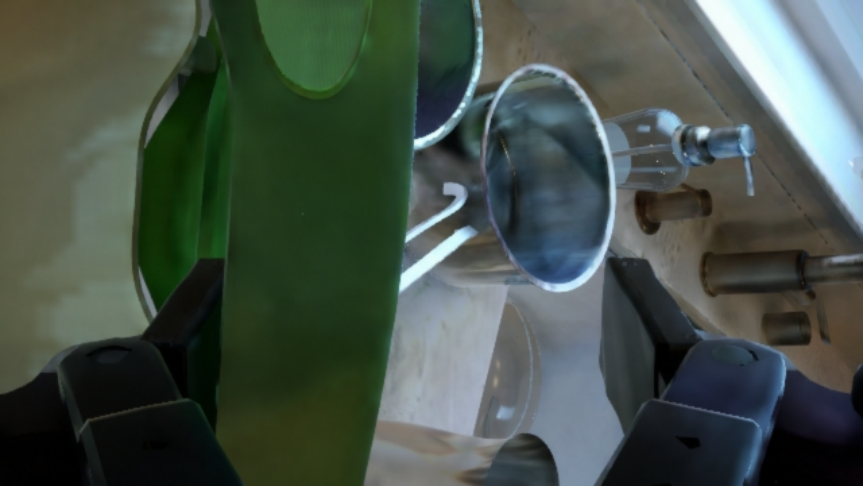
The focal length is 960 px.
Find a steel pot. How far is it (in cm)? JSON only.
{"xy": [496, 181], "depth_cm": 83.1}
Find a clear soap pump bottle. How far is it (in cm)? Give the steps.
Pixel: (665, 147)
Endpoints: (655, 106), (672, 188)
Size in the image = √((672 − 655)² + (188 − 106)²) = 84 px
Actual size ≈ 7.2 cm
Distance from the camera = focal length × actual size ÷ size in the image = 960 × 7.2 ÷ 84 = 82.3 cm
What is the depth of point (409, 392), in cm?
74.2
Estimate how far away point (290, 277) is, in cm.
13.4
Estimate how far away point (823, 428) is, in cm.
11.1
